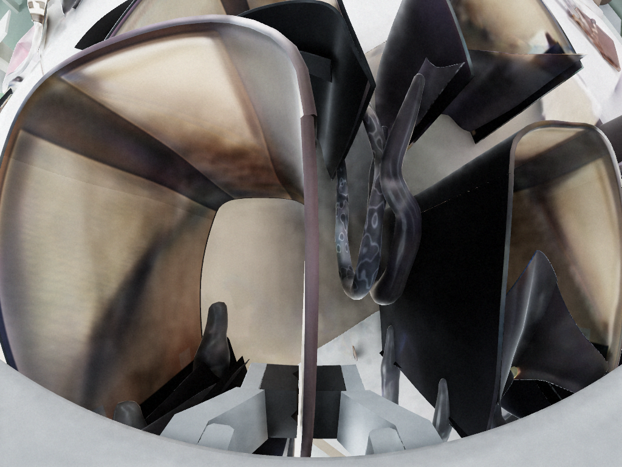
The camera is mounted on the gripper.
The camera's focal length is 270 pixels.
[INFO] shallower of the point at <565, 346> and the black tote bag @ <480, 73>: point at <565, 346>
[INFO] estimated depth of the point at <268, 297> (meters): 0.311
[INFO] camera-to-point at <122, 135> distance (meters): 0.103
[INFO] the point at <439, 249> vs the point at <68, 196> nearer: point at <68, 196>
